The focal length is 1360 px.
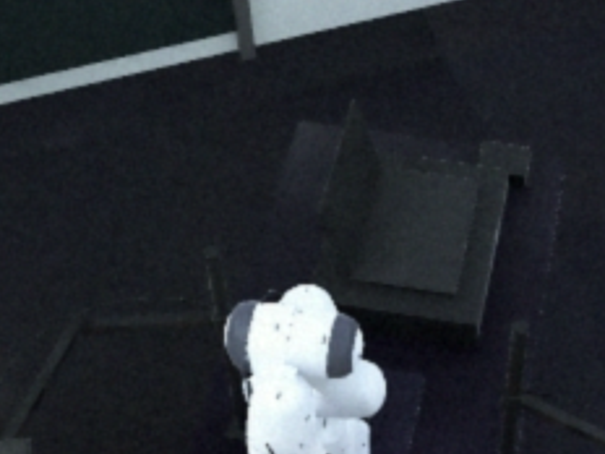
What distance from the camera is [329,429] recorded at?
2538mm

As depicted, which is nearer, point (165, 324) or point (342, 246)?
point (165, 324)

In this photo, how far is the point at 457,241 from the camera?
304.3 cm

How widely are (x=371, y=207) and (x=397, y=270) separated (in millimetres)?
191

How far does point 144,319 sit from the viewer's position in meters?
2.59

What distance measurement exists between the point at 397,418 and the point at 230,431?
35.2 centimetres

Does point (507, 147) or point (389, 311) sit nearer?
point (389, 311)

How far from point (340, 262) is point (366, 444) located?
416mm

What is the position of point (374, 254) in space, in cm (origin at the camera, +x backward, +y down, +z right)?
(-303.5, 6.1, 16.0)

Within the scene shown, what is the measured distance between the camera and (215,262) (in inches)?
96.03

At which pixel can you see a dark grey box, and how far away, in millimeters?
[361,303], 2973 millimeters

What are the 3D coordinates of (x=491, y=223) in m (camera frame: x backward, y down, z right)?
(-3.094, -0.009, 0.431)

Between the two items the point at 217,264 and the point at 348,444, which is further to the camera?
the point at 348,444

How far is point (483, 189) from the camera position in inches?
124.40

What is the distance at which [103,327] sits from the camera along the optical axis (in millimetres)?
2585

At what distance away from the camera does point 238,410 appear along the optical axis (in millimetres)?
2821

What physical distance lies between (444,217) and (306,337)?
103.6cm

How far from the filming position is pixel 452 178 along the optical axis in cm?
316.2
